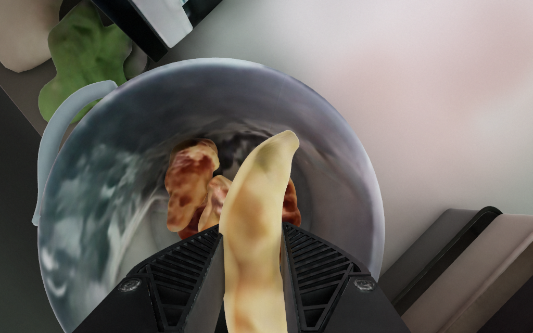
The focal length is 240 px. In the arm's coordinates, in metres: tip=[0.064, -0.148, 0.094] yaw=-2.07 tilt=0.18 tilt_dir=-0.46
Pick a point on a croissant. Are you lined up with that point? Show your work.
Croissant: at (187, 178)
Going straight down, the gripper lands at: (261, 213)
Gap right in the picture ≈ -0.064 m
Gap up in the picture ≈ 0.032 m
Picture right, in the arm's axes = (cos(yaw), sin(yaw)) = (cos(-2.07), sin(-2.07)) = (-0.479, -0.878)
Picture up, in the arm's axes = (-sin(yaw), cos(yaw)) = (0.878, -0.479)
Move = gap right × picture right + gap up × picture up = -0.064 × (-0.479, -0.878) + 0.032 × (0.878, -0.479) = (0.059, 0.041) m
Goal = tip + move = (0.064, -0.148) + (0.059, 0.041) = (0.123, -0.107) m
Length of the move = √(0.059² + 0.041²) = 0.072 m
Lined up (within 0.02 m)? 0.072 ≥ 0.02, so no
